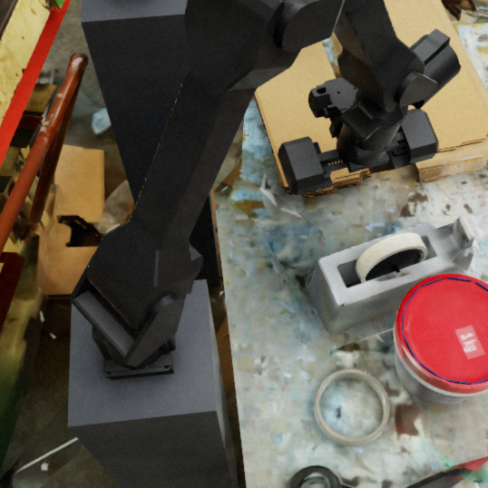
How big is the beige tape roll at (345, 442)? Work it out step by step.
Actual span ≈ 8.6 cm
Opposite edges: (339, 444), (363, 371)
Apparent span = √((363 - 339)² + (444 - 371)²) = 77 px
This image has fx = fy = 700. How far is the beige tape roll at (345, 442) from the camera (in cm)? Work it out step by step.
Distance from the camera = focal length × actual span / apparent span = 700 × 8.6 / 77 = 78.2 cm
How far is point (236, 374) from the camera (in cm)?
83.9
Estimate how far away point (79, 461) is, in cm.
147.4
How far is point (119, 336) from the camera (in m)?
0.600
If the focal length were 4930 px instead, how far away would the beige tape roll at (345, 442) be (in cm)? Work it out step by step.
Distance from the camera = focal length × actual span / apparent span = 4930 × 8.6 / 77 = 550.6 cm
